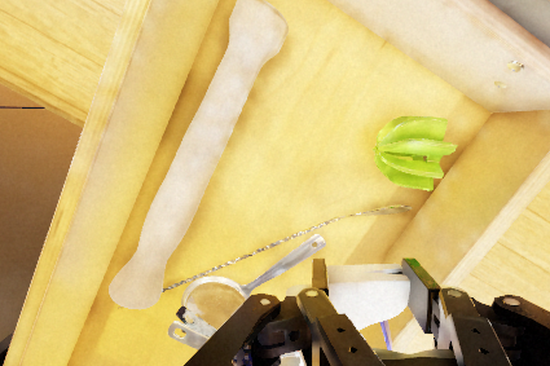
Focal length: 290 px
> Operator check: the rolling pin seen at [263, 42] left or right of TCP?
left
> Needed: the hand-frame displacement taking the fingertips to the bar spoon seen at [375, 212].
right 0.036 m; up 0.006 m; forward 0.120 m
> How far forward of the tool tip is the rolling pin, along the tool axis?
0.071 m
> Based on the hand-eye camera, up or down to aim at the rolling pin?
up
